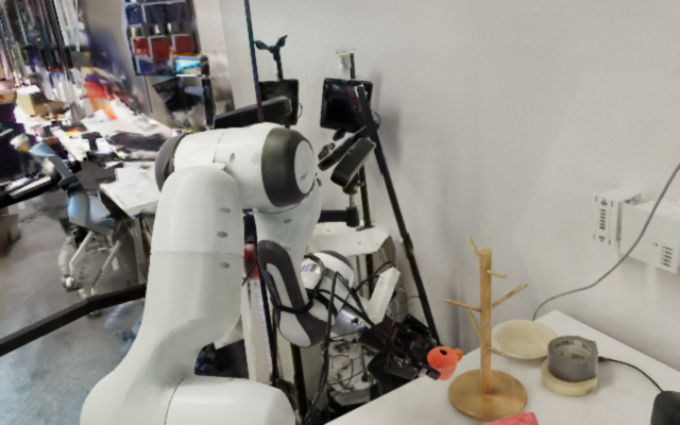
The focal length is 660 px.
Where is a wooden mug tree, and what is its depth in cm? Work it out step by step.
Location: (489, 404)
Opposite edges: (485, 248), (485, 421)
Size in the image = 421 - 248 = 173 px
True size ≈ 36.2 cm
Distance = focal length * true size / size in the image = 660 * 36.2 / 173 = 138.1 cm
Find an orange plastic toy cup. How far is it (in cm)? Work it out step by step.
Location: (442, 366)
Opposite edges: (428, 353), (455, 367)
Size in the image = sqrt((455 - 428)^2 + (367 - 353)^2) = 30 px
True size ≈ 6.2 cm
Distance = focal length * true size / size in the image = 660 * 6.2 / 30 = 136.4 cm
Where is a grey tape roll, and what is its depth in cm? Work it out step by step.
Location: (580, 351)
Opposite edges: (547, 359), (598, 359)
Size in the image = 598 - 547 = 51 px
True size ≈ 10.2 cm
Distance = focal length * true size / size in the image = 660 * 10.2 / 51 = 132.0 cm
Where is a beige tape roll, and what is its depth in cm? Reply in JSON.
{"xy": [587, 386], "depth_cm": 138.0}
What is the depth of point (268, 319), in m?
1.903
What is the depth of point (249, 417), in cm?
70.8
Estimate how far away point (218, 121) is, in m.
1.620
